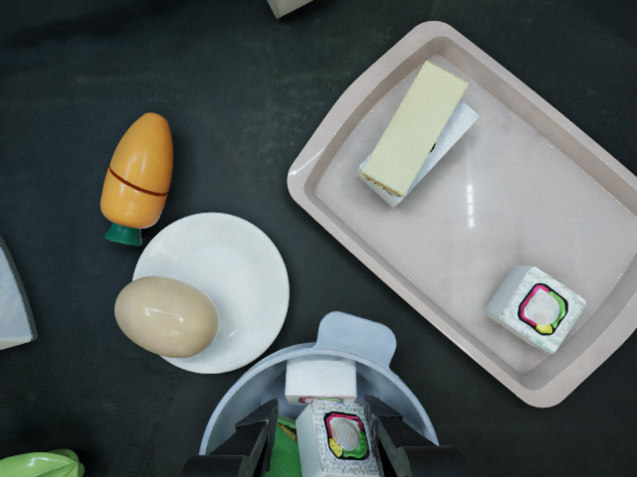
(1) Which is more close to camera, the spot at pixel (600, 282) or the egg seen at (179, 314)? Tell me briefly.
Solution: The egg seen at (179, 314) is in front.
(2) What distance separates the carrot seen at (140, 176) from the camera? Tell me briefly.
Solution: It's 8.4 inches away.
(3) Depth-wise, which is further back, the spot at pixel (306, 475) or the spot at pixel (209, 167)? Tell me briefly.
Solution: My answer is the spot at pixel (209, 167).
(4) the depth at the white sushi slice seen at (541, 302)? Tell me briefly.
Solution: I'd estimate 8.4 inches.
